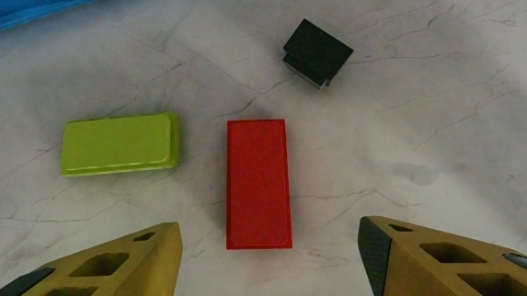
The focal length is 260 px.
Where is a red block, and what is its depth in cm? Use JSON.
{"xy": [252, 188], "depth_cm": 12.4}
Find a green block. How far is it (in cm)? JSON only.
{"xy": [134, 153], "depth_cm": 14.0}
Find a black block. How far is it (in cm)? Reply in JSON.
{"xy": [319, 47], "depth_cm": 13.5}
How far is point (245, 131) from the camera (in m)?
0.132
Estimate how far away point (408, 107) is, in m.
0.159
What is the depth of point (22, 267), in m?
0.138
